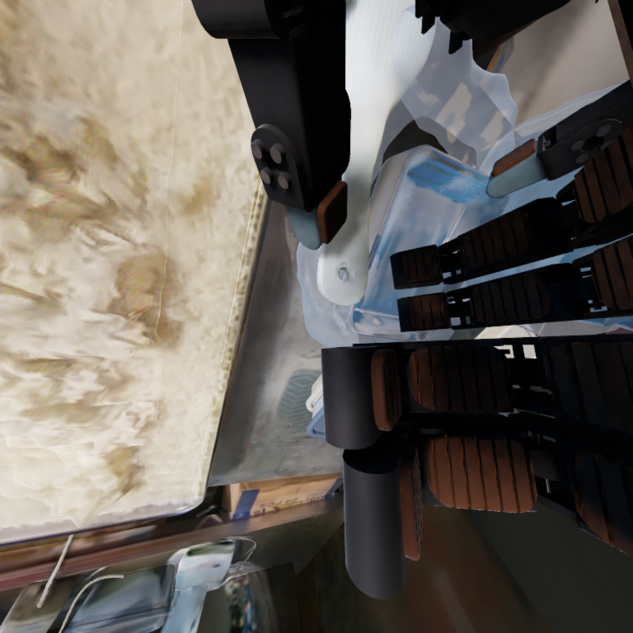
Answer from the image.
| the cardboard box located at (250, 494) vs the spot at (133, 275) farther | The cardboard box located at (250, 494). |
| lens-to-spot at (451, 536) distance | 53 cm. |
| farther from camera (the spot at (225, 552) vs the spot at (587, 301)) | The spot at (225, 552). |
